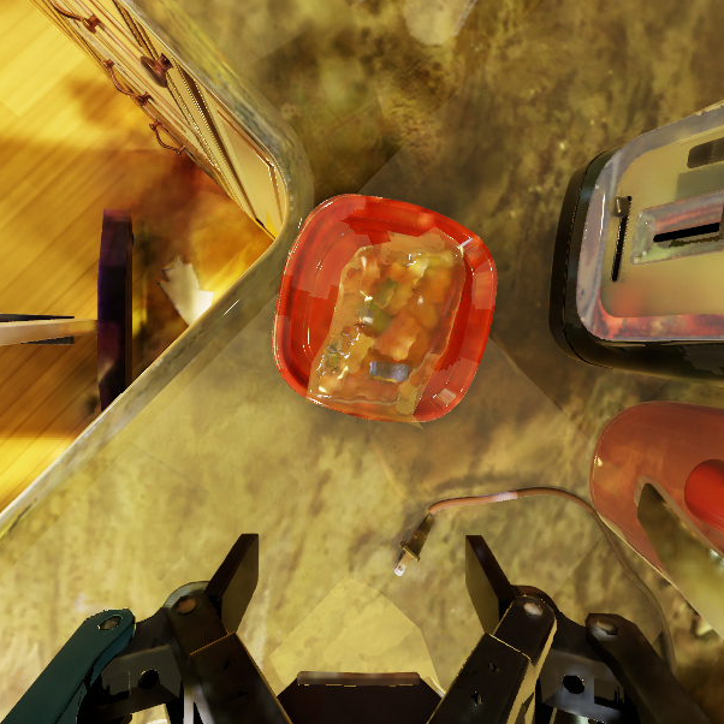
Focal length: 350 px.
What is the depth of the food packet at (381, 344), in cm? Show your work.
True size ≈ 13.0 cm
Endpoints: (362, 414), (412, 236)
Apparent size = √((412 - 362)² + (414 - 236)²) = 185 px
Depth = focal length × true size / apparent size = 350 × 13.0 / 185 = 24.6 cm
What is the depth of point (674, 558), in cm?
17.6
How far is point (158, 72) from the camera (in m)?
0.348
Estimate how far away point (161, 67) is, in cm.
35.4
